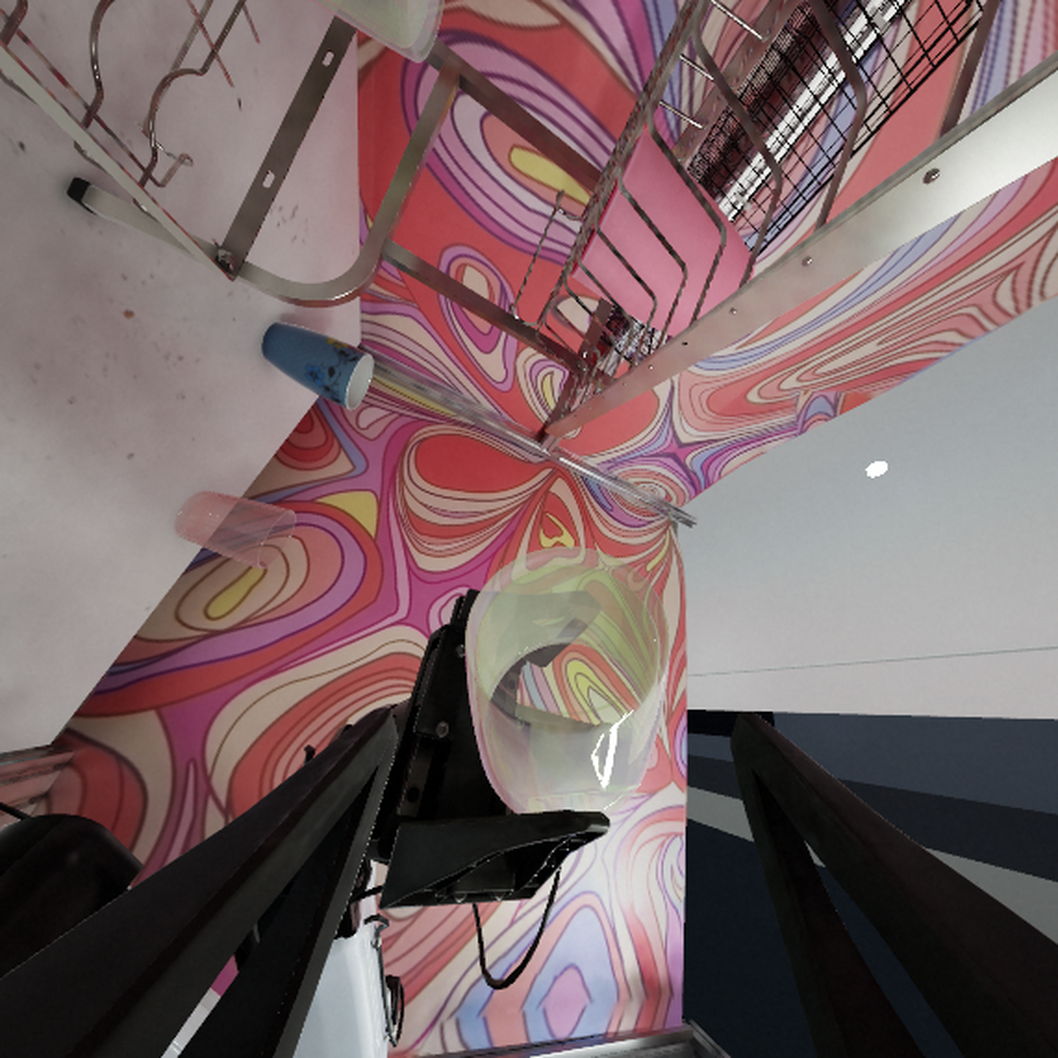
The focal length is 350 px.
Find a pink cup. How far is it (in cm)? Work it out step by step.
Pixel: (245, 530)
Edges: (226, 555), (241, 498)
Apparent span = √((241 − 226)² + (555 − 498)²) = 59 px
Physical span ≈ 7.1 cm
Distance from the camera = focal length × physical span / apparent span = 350 × 7.1 / 59 = 42.1 cm
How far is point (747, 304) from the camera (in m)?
0.105
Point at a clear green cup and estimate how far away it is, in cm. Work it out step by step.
Pixel: (556, 693)
Edges: (467, 676), (666, 684)
Apparent span = √((666 − 467)² + (684 − 676)²) = 199 px
Physical span ≈ 5.5 cm
Distance from the camera = focal length × physical span / apparent span = 350 × 5.5 / 199 = 9.7 cm
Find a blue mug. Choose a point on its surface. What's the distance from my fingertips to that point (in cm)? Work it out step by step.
Where the fingertips would meet: pixel (566, 734), depth ≈ 9.5 cm
Blue mug: pixel (336, 365), depth ≈ 43.8 cm
Ahead = object depth − fingertip depth = 43.8 − 9.5 = 34.3 cm
Right of the fingertips ≈ -28.8 cm
Down from the fingertips ≈ -25.5 cm
Distance = √(ahead² + right² + down²) = √(34.3² + (-28.8)² + (-25.5)²) = 51.5 cm
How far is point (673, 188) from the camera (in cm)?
19.0
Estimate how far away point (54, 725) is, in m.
0.360
